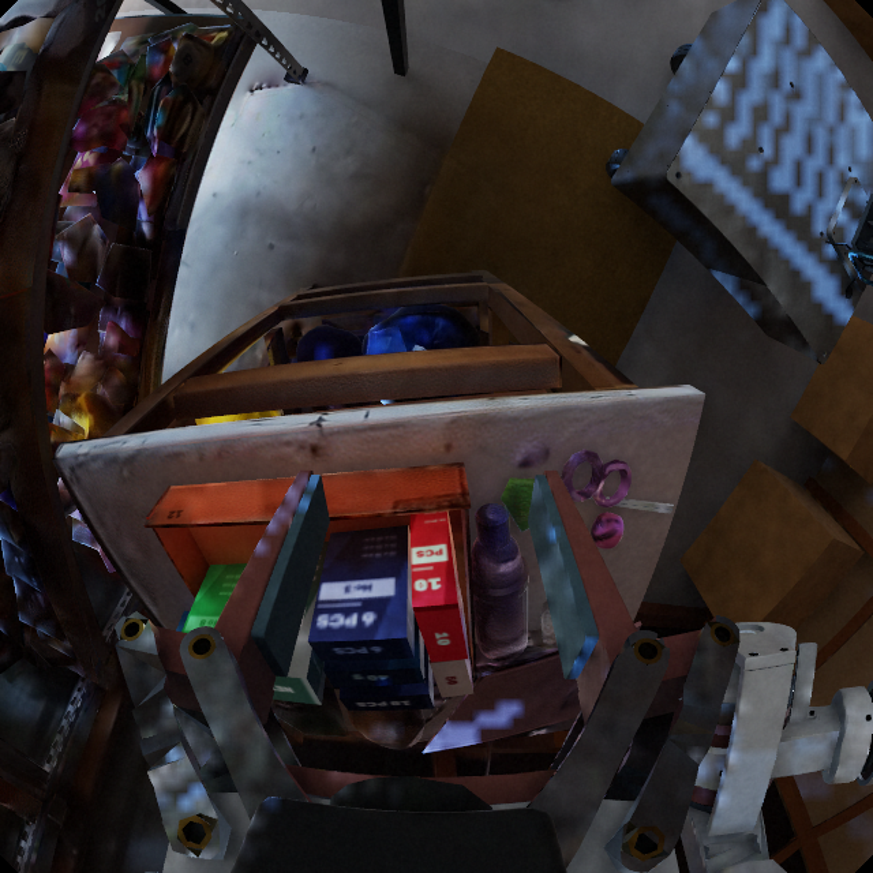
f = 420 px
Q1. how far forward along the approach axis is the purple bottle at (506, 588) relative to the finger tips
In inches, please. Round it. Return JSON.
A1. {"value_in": 3}

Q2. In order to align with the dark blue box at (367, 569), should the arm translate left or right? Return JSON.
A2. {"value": "left"}

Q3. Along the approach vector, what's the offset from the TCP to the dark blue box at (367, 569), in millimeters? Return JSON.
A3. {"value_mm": 56}

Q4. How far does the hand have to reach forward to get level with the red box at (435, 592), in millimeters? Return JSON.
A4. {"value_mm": 15}

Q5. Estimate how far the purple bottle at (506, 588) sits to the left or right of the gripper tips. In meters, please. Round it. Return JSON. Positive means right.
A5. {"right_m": 0.05}

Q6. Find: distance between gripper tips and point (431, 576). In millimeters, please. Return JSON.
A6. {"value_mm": 80}

